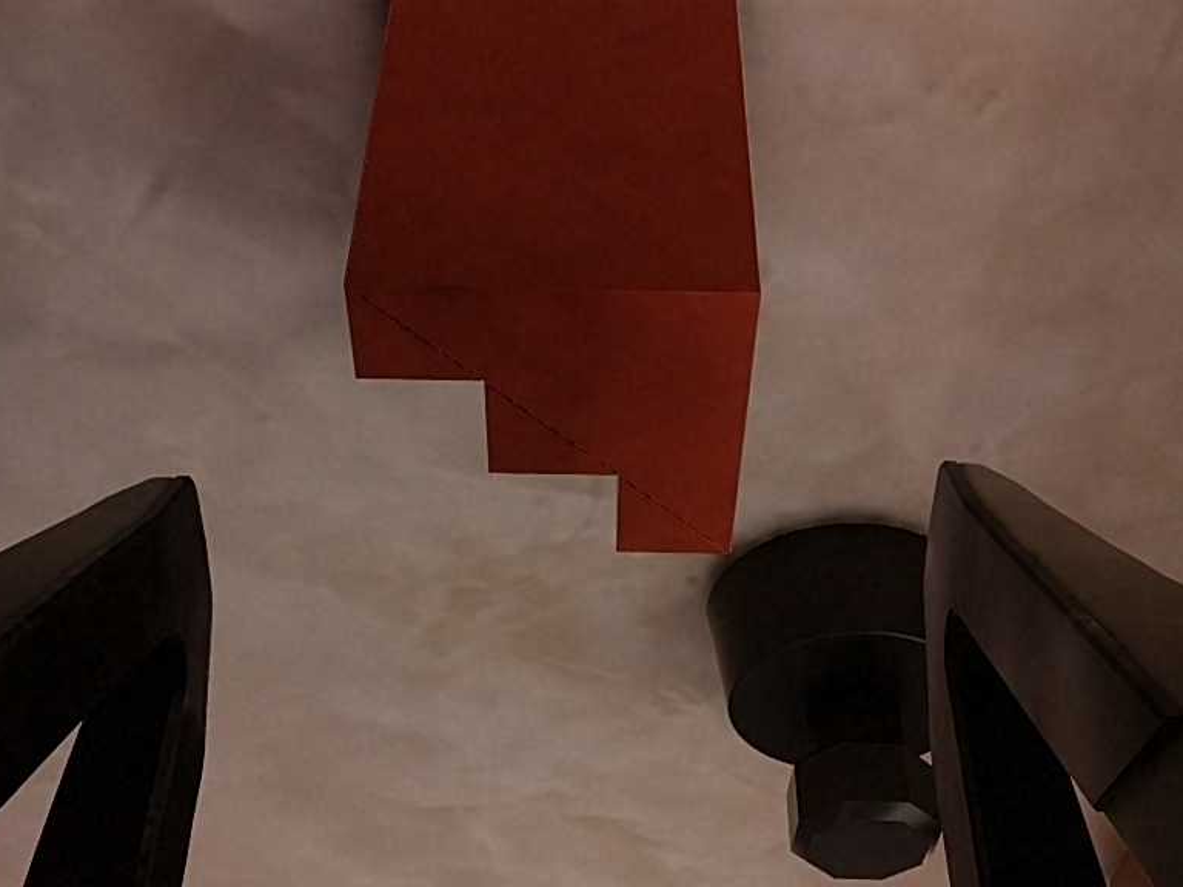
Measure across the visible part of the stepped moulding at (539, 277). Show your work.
Physical size ~ 4.0 cm
Endpoints: (345, 277), (760, 277)
Size in pixels = 760 - 345 = 415 px
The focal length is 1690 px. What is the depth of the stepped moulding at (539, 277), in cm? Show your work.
Depth = focal length * physical size / size in pixels = 1690 * 4.0 / 415 = 16.3 cm
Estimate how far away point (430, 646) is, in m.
0.298
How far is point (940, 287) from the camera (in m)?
0.234
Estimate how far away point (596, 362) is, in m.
0.168
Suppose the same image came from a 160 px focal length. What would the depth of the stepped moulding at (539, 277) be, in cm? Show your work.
Depth = focal length * physical size / size in pixels = 160 * 4.0 / 415 = 1.5 cm
